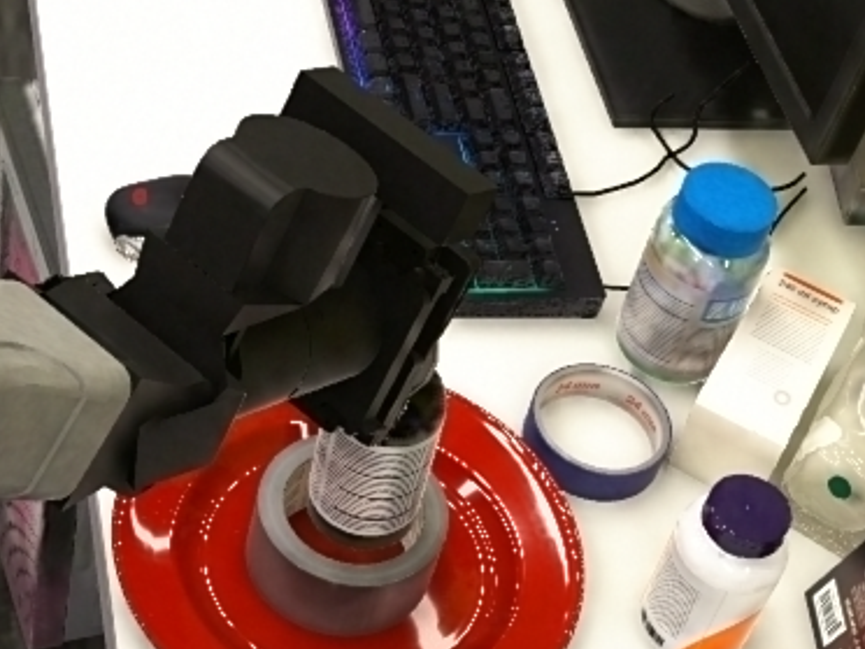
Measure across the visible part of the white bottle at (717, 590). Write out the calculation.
Real size ≈ 6.1 cm
Endpoints: (660, 560), (760, 613)
Apparent size = √((760 − 660)² + (613 − 560)²) = 113 px
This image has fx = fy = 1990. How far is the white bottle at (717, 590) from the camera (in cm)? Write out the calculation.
Distance = focal length × real size / apparent size = 1990 × 6.1 / 113 = 107.4 cm
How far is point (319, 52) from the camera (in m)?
1.37
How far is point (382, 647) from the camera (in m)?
1.07
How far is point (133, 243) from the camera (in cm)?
119.7
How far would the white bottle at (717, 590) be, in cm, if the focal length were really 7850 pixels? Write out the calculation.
Distance = focal length × real size / apparent size = 7850 × 6.1 / 113 = 423.8 cm
